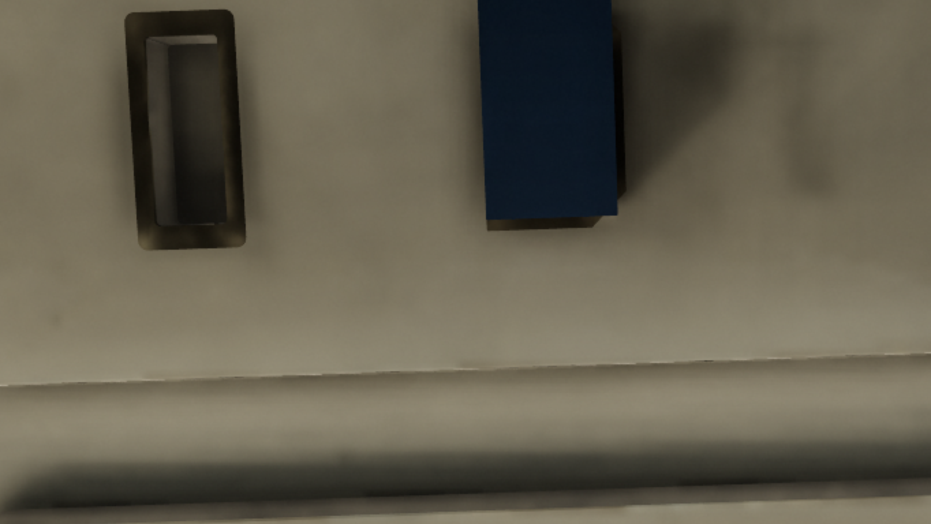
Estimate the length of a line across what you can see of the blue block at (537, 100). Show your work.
Physical size ≈ 1.2 cm
Edges: (482, 102), (614, 98)
Apparent size = √((614 − 482)² + (102 − 98)²) = 132 px
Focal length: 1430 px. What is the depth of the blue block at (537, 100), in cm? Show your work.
Depth = focal length × physical size ÷ apparent size = 1430 × 1.2 ÷ 132 = 13.0 cm
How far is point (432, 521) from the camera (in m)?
0.150
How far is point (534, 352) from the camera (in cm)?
14.8
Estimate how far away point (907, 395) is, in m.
0.157
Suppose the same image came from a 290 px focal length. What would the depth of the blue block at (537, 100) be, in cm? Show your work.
Depth = focal length × physical size ÷ apparent size = 290 × 1.2 ÷ 132 = 2.6 cm
